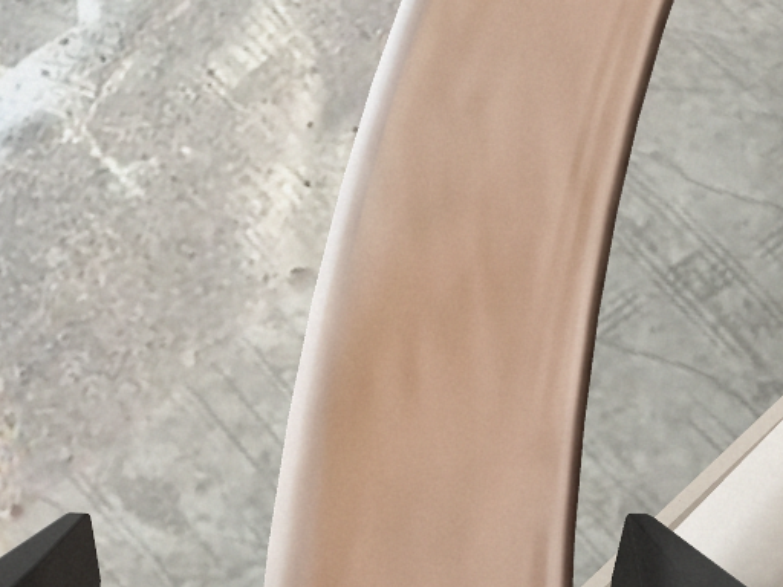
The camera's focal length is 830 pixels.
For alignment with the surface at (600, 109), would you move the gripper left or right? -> Right.
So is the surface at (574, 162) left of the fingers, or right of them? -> Right.
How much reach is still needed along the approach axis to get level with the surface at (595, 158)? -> 10 millimetres.
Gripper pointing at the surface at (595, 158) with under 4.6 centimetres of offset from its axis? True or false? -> False.
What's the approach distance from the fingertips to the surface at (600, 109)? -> 14 millimetres.
